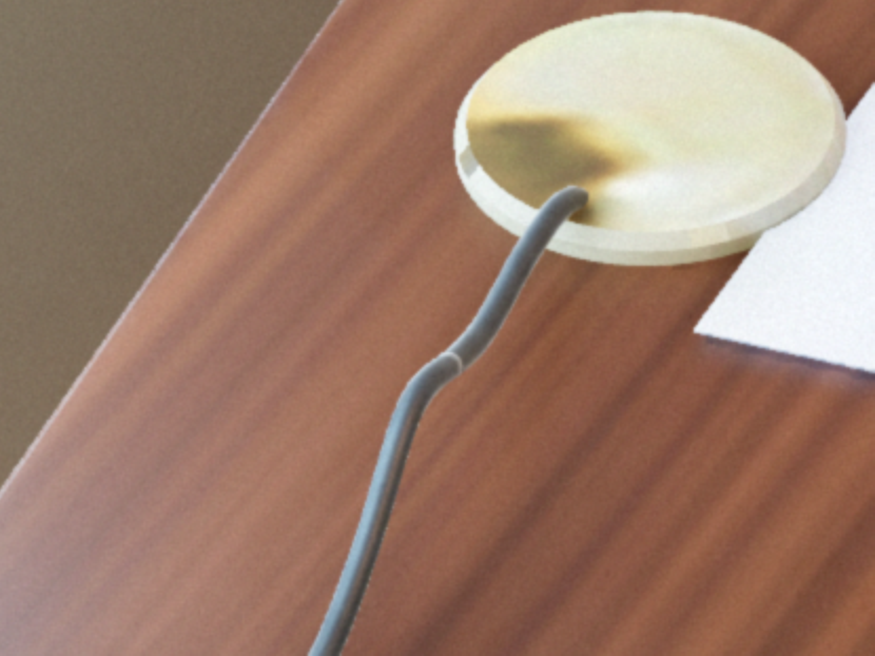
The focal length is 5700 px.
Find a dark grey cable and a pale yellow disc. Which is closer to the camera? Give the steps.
Dark grey cable: pixel (332, 635), depth ~ 84.9 cm
Pale yellow disc: pixel (595, 91), depth ~ 96.8 cm
Comparison: 84.9 < 96.8
Closer to the camera: dark grey cable
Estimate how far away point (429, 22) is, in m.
0.998
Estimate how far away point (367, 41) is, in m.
0.995
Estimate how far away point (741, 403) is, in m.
0.909
